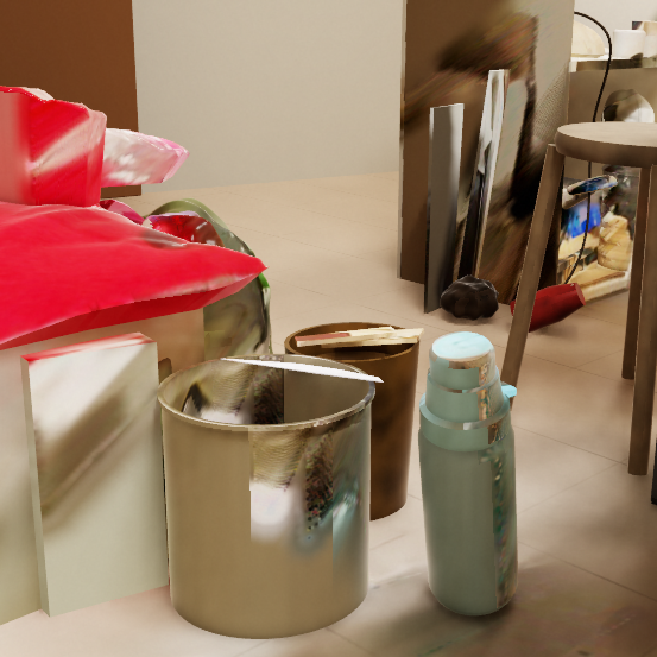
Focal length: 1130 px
- Can you estimate how long the light blue thermos is?
Options: 222mm | 315mm
- 315mm
- How far does the light blue thermos lie from the point of view of this shot?
Options: 2180mm | 1133mm | 306mm | 589mm
- 1133mm
- how wide would u say the beige cylindrical container near column 288, row 431 is
Options: 212mm | 51mm | 104mm
- 212mm
- Tell me how long the beige cylindrical container near column 288, row 431 is, end to end.
Options: 176mm | 313mm
- 313mm
